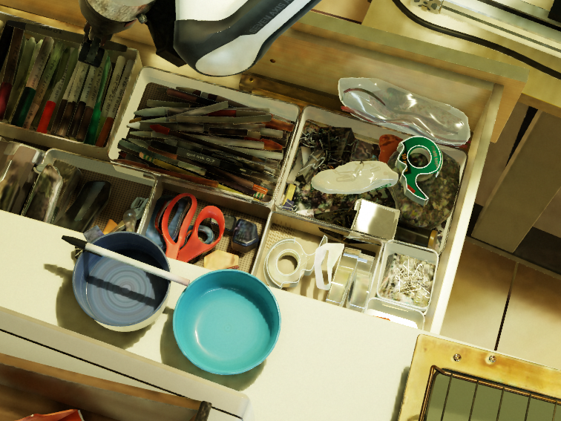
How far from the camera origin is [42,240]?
4.448ft

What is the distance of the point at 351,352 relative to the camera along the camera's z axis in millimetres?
1320

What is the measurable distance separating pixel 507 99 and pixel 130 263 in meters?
0.555

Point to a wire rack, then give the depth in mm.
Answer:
(543, 398), 1171 mm

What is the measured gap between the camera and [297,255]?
1542 millimetres

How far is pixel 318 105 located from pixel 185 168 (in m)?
0.208

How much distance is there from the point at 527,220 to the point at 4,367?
1.249m

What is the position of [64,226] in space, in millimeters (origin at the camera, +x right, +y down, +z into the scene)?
(-278, 20, 1532)

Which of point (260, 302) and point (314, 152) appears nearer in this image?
point (260, 302)

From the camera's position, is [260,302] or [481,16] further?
[481,16]

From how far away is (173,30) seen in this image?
1.355m

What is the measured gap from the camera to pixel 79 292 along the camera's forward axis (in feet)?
4.271

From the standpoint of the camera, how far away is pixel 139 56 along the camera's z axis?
1603mm

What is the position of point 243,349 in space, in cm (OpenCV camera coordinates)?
(-4.1, 15.4, 131.4)

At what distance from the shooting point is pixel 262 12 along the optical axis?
46.12 inches

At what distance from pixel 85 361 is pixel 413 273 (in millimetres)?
614

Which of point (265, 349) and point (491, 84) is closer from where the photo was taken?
point (265, 349)

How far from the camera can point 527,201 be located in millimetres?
1954
